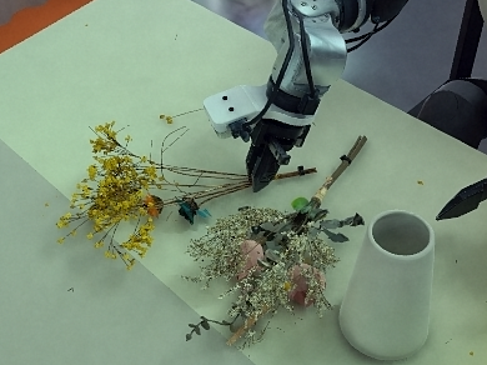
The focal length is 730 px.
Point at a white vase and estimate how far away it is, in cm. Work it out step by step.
Pixel: (395, 284)
Endpoints: (348, 281), (431, 288)
Size in the image = sqrt((431 - 348)^2 + (288 - 281)^2) = 83 px
Real size: about 7.2 cm
Distance from the camera = focal length * real size / size in the image = 730 * 7.2 / 83 = 63.3 cm
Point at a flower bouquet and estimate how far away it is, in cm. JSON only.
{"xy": [190, 205], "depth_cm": 80.7}
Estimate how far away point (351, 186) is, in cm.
83.6
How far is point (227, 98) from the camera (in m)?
0.764
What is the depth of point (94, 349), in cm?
72.3
